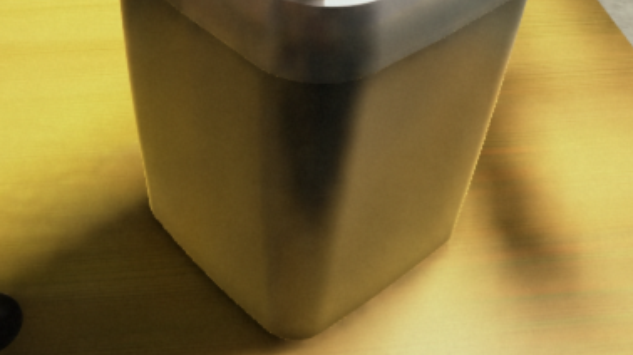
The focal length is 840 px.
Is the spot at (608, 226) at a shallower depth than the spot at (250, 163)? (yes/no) No.
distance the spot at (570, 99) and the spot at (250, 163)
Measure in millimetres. Roughly 446 mm.
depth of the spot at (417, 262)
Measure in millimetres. Roughly 674 mm.
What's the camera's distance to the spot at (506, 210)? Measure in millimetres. Roughly 730 mm.
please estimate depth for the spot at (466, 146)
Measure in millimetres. Roughly 600 mm.
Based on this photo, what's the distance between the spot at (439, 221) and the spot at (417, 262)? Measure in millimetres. Roughly 41 mm.
